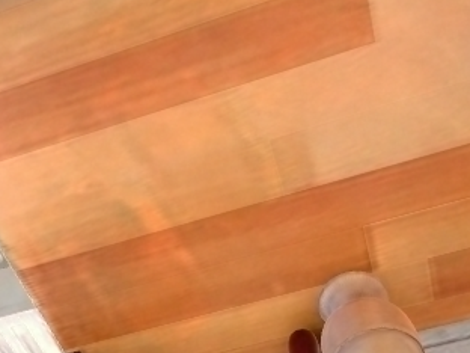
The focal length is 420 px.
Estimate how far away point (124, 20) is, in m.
0.191
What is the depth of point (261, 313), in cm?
25.6
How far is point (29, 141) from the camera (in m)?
0.214
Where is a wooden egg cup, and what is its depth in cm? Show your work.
Pixel: (369, 306)
Edges: (321, 343), (402, 310)
Size in pixels = √((402 - 321)² + (343 - 310)²) = 87 px
Physical size ≈ 4.3 cm
Distance = focal length · physical size / size in pixels = 420 · 4.3 / 87 = 20.8 cm
